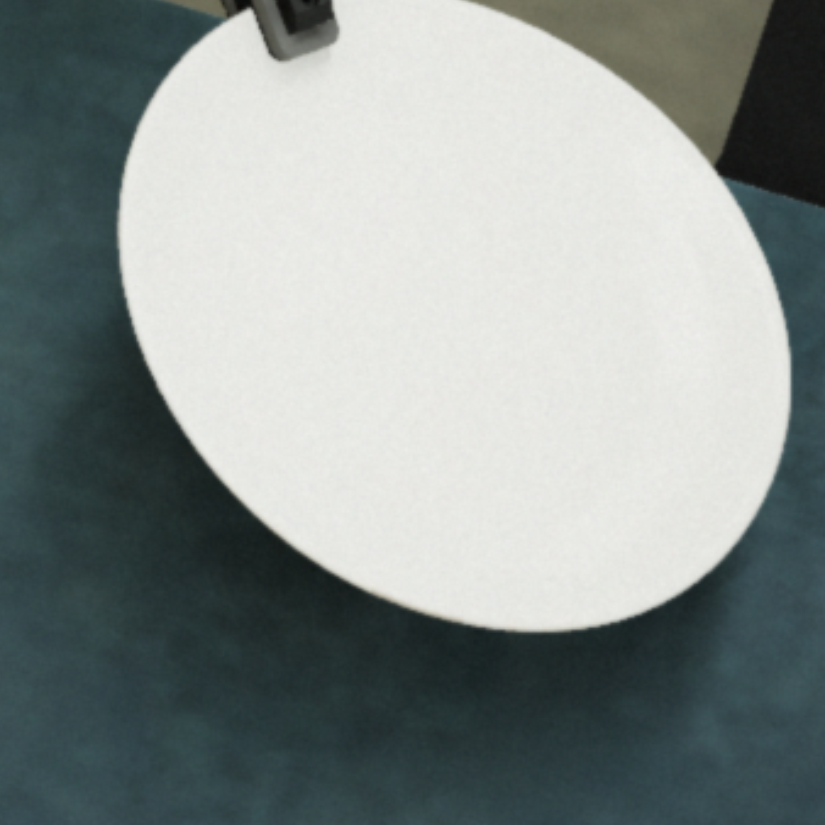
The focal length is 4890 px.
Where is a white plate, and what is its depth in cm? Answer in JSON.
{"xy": [535, 377], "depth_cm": 140.1}
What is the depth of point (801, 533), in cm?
148.3
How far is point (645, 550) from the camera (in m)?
1.372
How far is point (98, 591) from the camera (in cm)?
142.9
